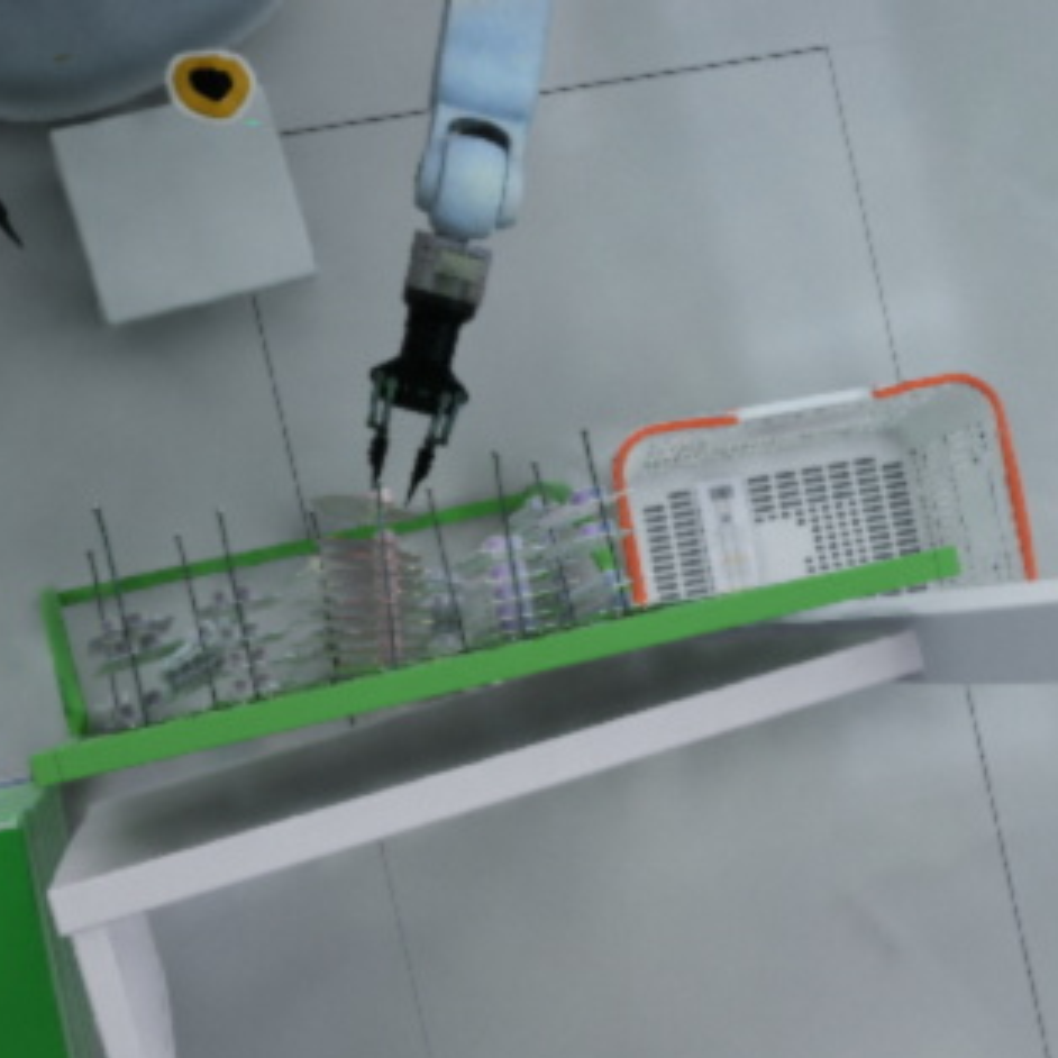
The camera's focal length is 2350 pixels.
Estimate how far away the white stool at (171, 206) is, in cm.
264.0
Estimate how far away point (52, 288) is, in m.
2.84
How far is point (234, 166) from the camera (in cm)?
272.0
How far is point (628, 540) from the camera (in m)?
2.78
